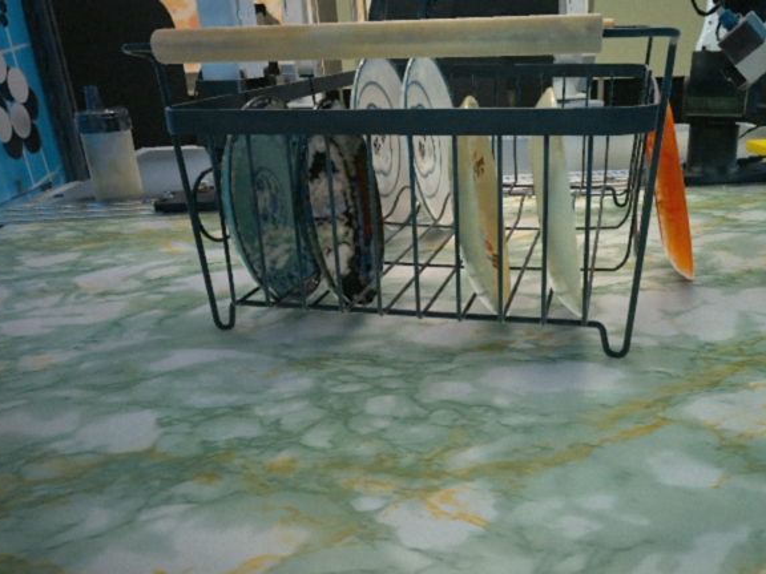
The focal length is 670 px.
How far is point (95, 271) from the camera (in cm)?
61.5
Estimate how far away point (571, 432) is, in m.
0.347
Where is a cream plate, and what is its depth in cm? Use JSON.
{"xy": [567, 250], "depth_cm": 38.2}
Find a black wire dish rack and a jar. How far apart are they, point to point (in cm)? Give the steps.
Black wire dish rack: at (585, 32), depth ≈ 32.2 cm
Jar: at (125, 184), depth ≈ 86.9 cm
Difference across the image ≈ 50.2 cm
Depth difference = 86.9 - 32.2 = 54.7 cm
Straight-line distance = sqrt(difference across the image^2 + depth difference^2) = sqrt(50.2^2 + 54.7^2) = 74.2 cm
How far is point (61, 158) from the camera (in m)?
1.021
